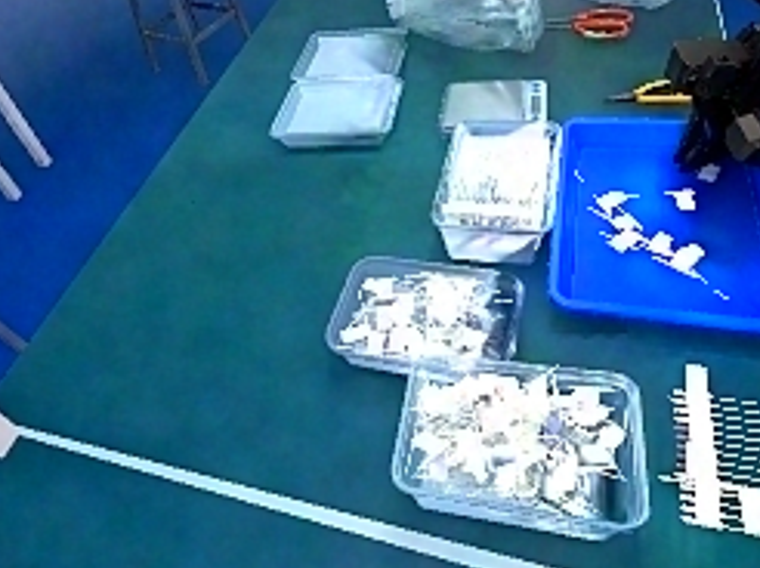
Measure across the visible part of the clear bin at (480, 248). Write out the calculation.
Physical size: about 12.4 cm
Edges: (439, 184), (556, 194)
Apparent size = sqrt((556 - 439)^2 + (194 - 184)^2) = 117 px
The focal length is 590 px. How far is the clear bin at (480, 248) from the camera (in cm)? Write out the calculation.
Distance = focal length * physical size / apparent size = 590 * 12.4 / 117 = 62.5 cm
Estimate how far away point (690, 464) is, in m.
0.462
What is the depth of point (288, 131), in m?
0.852
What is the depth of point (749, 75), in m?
0.526
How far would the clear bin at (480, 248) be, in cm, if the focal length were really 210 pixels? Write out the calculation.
Distance = focal length * physical size / apparent size = 210 * 12.4 / 117 = 22.3 cm
